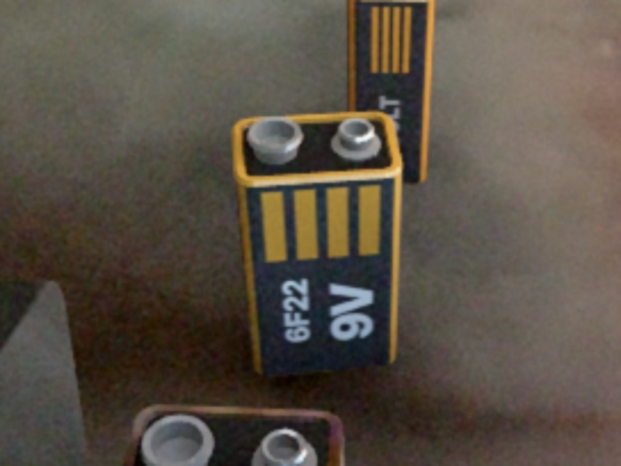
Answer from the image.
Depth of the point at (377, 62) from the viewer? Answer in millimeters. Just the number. 229
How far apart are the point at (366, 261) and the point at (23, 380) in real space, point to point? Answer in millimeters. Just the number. 98
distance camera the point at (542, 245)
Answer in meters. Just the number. 0.235
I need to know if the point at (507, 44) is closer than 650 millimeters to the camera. yes
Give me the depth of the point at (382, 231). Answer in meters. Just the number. 0.189
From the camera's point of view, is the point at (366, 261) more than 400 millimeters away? no
